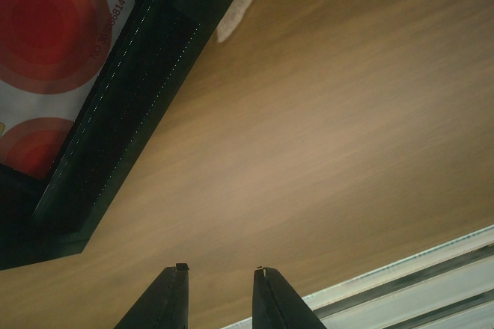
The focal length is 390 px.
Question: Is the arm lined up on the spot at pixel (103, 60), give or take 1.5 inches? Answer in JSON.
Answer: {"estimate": false}

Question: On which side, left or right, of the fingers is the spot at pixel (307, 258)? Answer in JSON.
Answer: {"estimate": "right"}

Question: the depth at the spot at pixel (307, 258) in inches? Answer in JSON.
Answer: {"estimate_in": 8.0}

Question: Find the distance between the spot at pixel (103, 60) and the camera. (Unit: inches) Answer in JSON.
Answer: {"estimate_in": 6.0}

